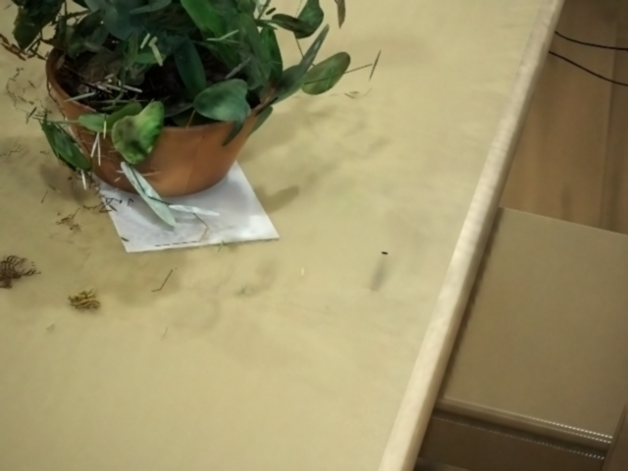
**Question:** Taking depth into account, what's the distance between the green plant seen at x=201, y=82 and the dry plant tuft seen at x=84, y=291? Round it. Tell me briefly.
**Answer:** About 22cm apart.

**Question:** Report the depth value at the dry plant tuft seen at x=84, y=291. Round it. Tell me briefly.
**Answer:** Close to 150cm.

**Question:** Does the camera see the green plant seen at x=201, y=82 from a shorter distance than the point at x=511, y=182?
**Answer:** Yes.

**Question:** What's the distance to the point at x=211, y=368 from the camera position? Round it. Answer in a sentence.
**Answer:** It's about 144cm away.

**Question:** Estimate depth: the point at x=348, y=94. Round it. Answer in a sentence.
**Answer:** I'd say 182cm.

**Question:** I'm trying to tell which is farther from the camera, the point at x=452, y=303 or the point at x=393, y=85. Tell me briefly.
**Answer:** Farther: the point at x=393, y=85

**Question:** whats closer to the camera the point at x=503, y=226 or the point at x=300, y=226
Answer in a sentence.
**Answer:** That's the point at x=300, y=226.

